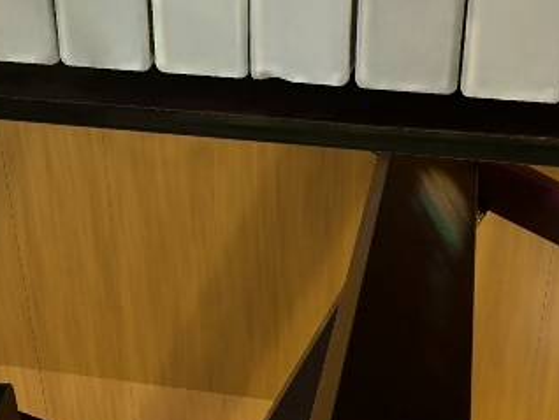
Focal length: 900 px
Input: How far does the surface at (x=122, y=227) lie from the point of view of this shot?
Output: 118.4 centimeters
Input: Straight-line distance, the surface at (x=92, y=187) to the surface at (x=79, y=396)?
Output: 36.3 centimeters
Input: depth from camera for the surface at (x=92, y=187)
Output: 116.2 centimeters
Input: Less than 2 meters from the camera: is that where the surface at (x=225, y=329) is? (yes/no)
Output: Yes
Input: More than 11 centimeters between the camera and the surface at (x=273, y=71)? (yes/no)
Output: Yes
